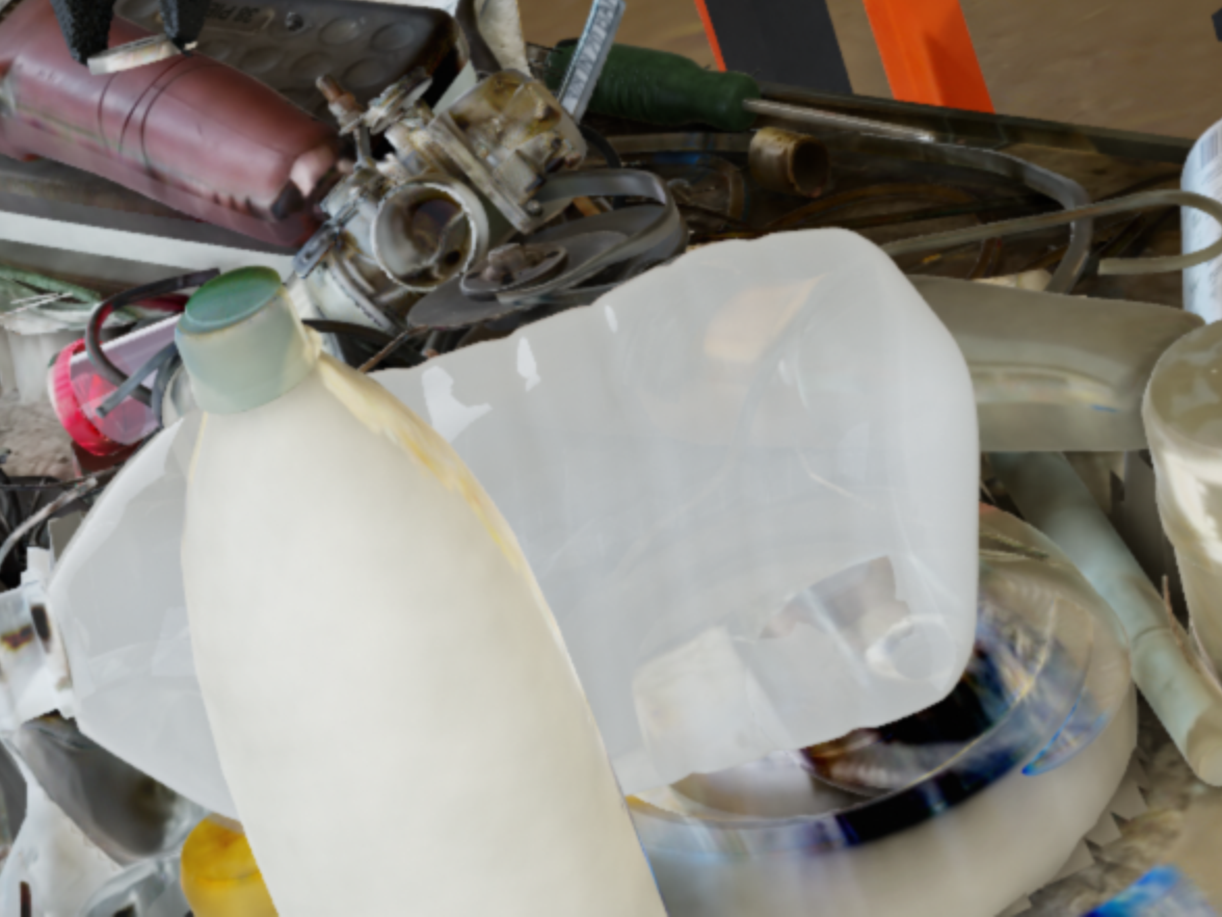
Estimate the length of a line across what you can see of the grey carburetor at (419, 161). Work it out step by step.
Physical size ≈ 11.4 cm
Edge pixels: (295, 256), (531, 76)
Size in the image = sqrt((531 - 295)^2 + (256 - 76)^2) = 297 px
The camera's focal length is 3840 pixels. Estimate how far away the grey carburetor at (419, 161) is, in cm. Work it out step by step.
Distance = focal length * physical size / size in the image = 3840 * 11.4 / 297 = 147.4 cm
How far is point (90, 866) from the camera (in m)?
1.220
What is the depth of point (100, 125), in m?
1.562
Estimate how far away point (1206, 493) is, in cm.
116.7
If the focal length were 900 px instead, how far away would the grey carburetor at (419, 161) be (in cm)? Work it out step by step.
Distance = focal length * physical size / size in the image = 900 * 11.4 / 297 = 34.5 cm
